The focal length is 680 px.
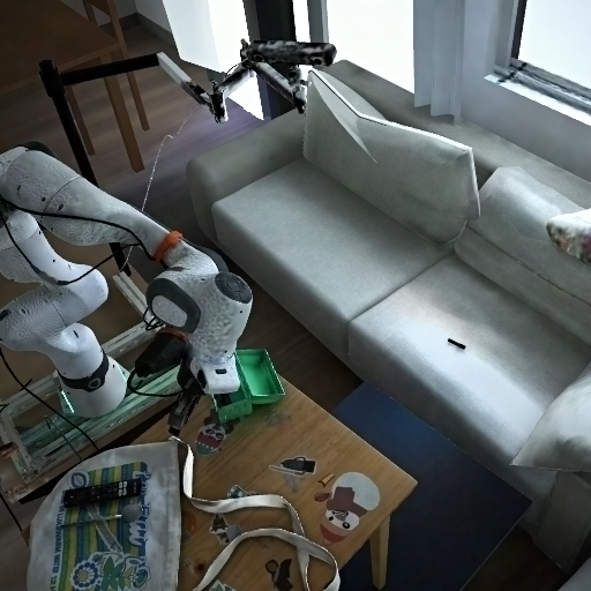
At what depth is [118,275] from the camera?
2110 millimetres

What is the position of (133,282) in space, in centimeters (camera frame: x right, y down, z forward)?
(-50.0, -4.1, 208.3)

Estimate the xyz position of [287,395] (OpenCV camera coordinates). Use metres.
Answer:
(-0.016, 0.218, 1.475)

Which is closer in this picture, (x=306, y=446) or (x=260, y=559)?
(x=260, y=559)

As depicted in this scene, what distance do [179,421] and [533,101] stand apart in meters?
1.93

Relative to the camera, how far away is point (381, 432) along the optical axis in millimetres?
1997

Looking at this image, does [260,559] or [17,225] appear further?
[17,225]

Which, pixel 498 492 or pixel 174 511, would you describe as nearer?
pixel 174 511

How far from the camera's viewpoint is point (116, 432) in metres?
1.71

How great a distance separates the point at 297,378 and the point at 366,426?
0.71 meters

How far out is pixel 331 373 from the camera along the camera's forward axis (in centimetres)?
269.4

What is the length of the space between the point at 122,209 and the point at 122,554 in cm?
63.8

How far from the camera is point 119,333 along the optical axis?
194.2 cm

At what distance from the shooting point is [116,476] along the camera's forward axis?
1370 mm

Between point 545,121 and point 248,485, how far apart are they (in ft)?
6.08

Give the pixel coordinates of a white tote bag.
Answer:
(110,565)

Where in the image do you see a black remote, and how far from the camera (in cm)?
(122,487), 133.3 cm

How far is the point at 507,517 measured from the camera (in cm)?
178.5

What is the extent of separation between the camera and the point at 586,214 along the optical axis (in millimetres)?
2194
